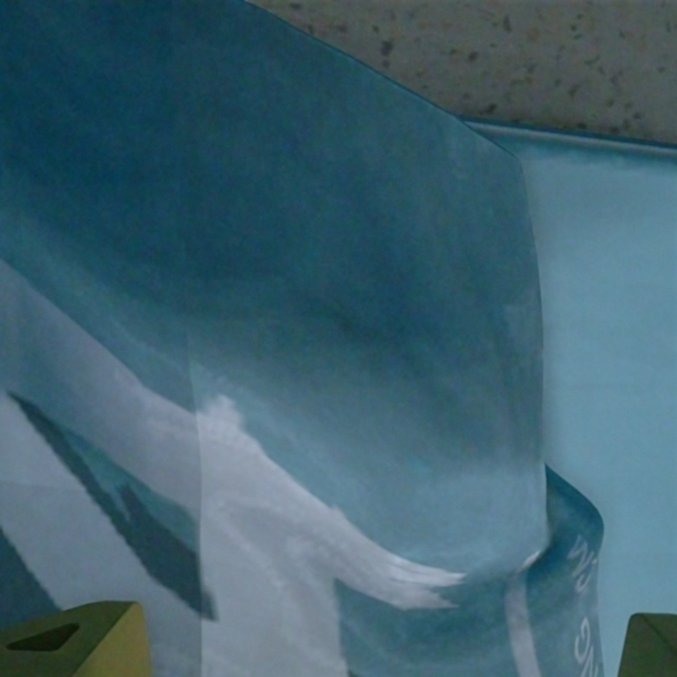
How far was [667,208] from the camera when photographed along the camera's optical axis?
0.138 m

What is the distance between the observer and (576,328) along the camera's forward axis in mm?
139

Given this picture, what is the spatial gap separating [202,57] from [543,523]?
3.08 inches

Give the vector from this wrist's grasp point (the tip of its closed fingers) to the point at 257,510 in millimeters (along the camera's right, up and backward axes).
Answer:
(-17, 12, -12)

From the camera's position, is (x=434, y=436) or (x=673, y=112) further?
(x=673, y=112)

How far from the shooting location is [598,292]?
139 millimetres

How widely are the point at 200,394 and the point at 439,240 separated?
38mm

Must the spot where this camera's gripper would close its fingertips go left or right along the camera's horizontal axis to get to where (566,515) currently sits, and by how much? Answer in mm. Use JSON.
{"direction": "right", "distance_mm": 28}

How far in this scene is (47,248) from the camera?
0.108 meters

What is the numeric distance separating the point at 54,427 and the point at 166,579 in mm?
28

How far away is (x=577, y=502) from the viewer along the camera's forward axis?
0.117 metres

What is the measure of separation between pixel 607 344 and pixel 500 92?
99 millimetres

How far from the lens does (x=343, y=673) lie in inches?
4.22

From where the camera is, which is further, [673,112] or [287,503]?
[673,112]

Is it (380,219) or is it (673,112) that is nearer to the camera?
(380,219)

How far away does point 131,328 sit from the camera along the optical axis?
0.106m

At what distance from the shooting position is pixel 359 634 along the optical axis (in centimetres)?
10.8

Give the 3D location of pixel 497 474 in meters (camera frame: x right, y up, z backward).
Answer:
(0.022, -0.019, -0.109)

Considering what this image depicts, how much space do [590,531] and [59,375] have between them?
81mm

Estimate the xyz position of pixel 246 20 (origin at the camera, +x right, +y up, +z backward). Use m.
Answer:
(-0.011, 0.039, -0.096)

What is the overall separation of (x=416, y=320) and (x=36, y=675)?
6.0cm

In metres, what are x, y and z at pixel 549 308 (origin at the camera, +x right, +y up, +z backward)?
(0.037, 0.005, -0.137)

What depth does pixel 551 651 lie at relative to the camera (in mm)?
110

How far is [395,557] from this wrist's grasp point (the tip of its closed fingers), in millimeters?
15
